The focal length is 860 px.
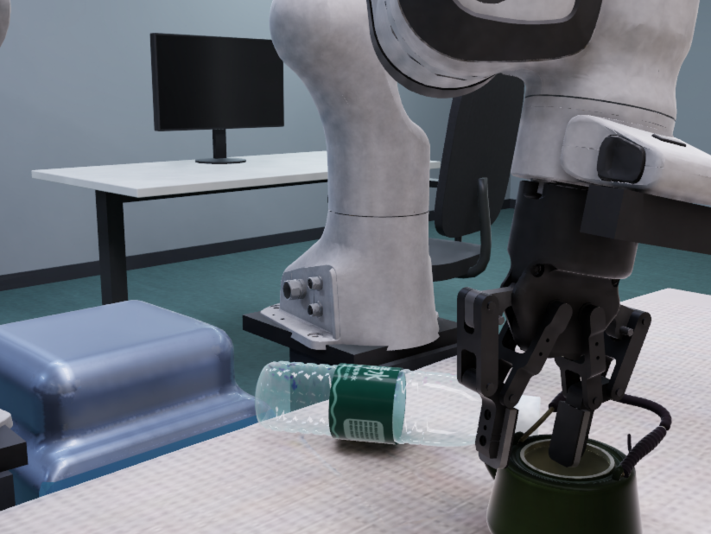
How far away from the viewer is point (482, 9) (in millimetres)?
444

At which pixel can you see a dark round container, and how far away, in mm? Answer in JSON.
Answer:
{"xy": [536, 528], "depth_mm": 514}

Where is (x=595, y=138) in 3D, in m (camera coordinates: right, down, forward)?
(0.128, -0.069, 0.459)

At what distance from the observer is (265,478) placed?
643 mm

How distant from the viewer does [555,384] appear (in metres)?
0.840

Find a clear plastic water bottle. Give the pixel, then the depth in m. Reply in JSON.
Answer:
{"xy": [402, 399], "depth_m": 0.672}

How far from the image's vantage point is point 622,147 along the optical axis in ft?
1.458

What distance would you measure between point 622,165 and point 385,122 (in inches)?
17.70

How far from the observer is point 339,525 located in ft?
1.882

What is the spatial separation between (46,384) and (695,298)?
846mm

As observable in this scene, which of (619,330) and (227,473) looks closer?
(619,330)

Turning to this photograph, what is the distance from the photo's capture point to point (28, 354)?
84.6cm

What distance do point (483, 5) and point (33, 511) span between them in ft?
1.445

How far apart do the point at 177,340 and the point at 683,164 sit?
0.595 meters

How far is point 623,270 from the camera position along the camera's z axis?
489mm

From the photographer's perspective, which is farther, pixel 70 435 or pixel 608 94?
pixel 70 435

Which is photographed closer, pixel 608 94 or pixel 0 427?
pixel 608 94

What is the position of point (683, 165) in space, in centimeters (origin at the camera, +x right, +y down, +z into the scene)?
(16.4, -5.1, 42.7)

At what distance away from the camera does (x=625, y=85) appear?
465 mm
